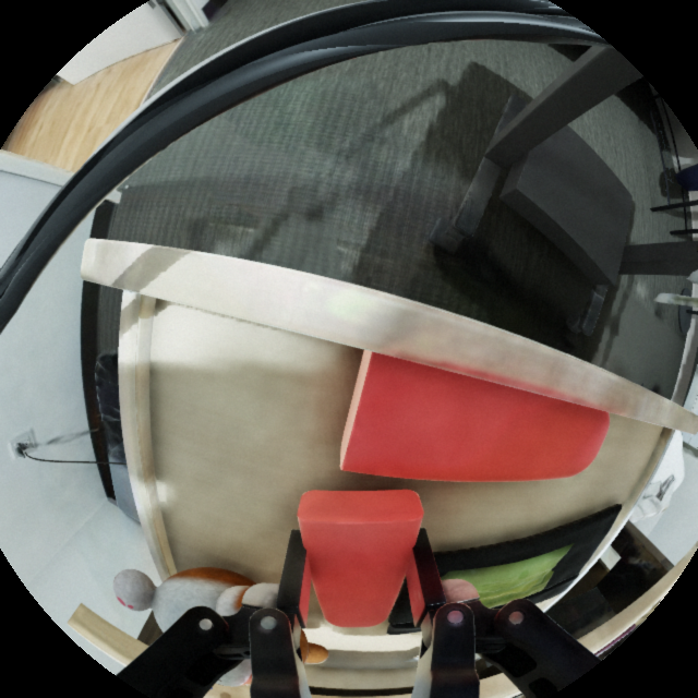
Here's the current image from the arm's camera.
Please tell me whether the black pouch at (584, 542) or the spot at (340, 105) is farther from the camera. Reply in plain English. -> As for the black pouch at (584, 542) and the spot at (340, 105), the farther away is the spot at (340, 105).
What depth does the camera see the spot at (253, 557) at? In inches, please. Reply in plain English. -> From the lens, the spot at (253, 557) is about 4.5in away.
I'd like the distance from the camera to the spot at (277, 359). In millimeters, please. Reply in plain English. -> The distance from the camera to the spot at (277, 359) is 94mm.
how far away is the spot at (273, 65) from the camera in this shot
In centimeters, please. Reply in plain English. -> The distance from the camera to the spot at (273, 65) is 1.8cm.
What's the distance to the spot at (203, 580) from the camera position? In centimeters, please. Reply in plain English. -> The spot at (203, 580) lies at roughly 9.3cm from the camera.
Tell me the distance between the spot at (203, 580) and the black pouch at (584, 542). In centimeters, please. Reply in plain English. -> The estimated distance from the black pouch at (584, 542) to the spot at (203, 580) is 23.9cm.
